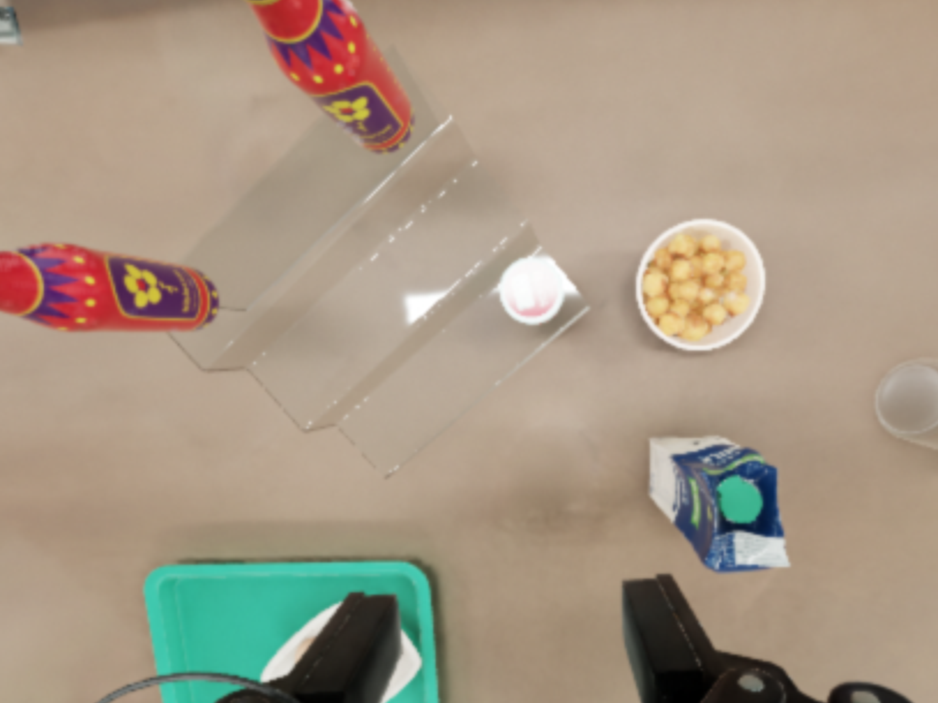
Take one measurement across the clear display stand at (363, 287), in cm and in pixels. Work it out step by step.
Physical size ≈ 26.9 cm
Opposite edges: (265, 171), (467, 410)
Size in the image = sqrt((467 - 265)^2 + (410 - 171)^2) = 313 px
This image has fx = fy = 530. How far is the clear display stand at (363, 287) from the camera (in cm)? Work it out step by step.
Distance from the camera = focal length * physical size / size in the image = 530 * 26.9 / 313 = 45.5 cm
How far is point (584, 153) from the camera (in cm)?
53.0
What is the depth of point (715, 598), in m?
0.605
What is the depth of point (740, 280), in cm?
48.8
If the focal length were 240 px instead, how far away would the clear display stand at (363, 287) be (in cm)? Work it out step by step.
Distance from the camera = focal length * physical size / size in the image = 240 * 26.9 / 313 = 20.6 cm
